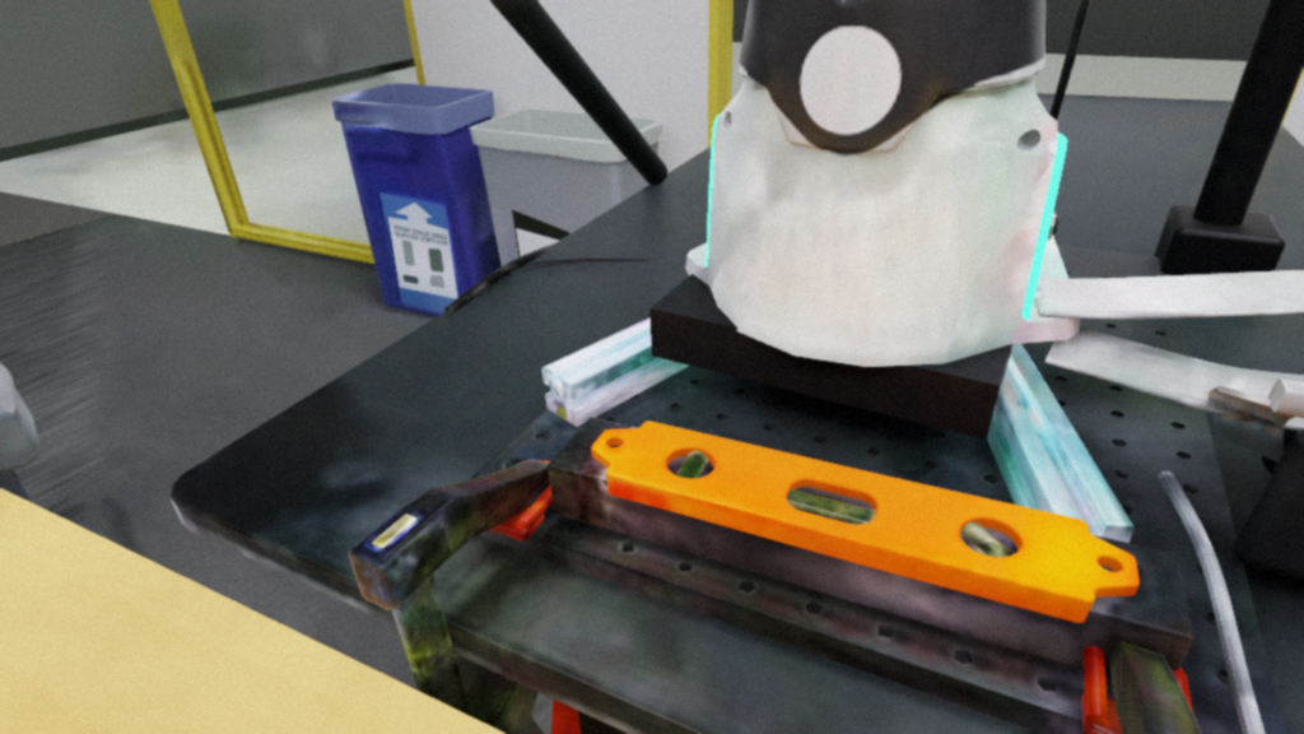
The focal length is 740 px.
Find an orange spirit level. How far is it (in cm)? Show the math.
Position in the image: (958, 537)
Edge pixels: (566, 442), (1191, 627)
Apparent size = sqrt((1191 - 566)^2 + (627 - 442)^2) = 652 px
Physical size ≈ 22.0 cm
Distance = focal length * physical size / apparent size = 740 * 22.0 / 652 = 25.0 cm
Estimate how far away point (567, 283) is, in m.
0.557
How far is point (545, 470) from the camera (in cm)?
31.3
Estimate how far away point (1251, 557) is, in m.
0.270
